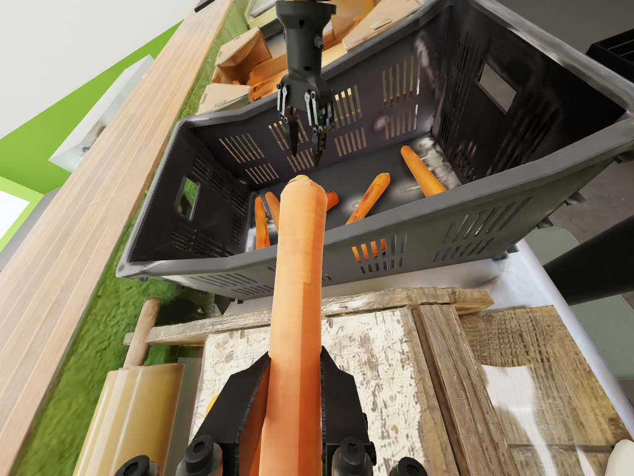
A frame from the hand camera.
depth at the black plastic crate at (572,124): 8 inches
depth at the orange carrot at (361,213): 18 inches
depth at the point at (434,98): 18 inches
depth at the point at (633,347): 27 inches
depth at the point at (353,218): 18 inches
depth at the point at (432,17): 13 inches
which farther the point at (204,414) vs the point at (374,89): The point at (374,89)
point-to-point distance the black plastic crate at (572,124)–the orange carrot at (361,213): 12 inches
